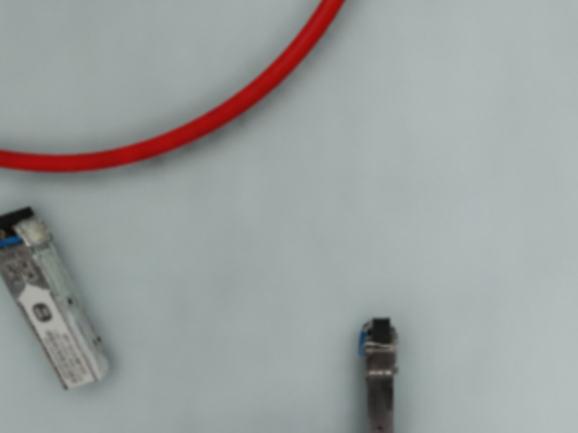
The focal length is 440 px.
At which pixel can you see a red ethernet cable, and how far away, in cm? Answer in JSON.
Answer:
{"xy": [211, 118], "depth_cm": 13.7}

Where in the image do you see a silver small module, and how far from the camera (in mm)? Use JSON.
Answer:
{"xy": [35, 256], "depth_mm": 157}

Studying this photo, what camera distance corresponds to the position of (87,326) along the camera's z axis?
0.547ft

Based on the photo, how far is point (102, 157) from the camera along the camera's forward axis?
0.484 feet

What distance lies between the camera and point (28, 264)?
0.518 ft

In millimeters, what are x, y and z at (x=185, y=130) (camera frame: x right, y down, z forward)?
(-26, -26, 140)

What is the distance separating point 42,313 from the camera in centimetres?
16.2

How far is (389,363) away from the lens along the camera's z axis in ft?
0.447

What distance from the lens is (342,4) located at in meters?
0.123

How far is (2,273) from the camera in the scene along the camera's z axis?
0.160m

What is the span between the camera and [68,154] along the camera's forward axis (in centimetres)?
15.3
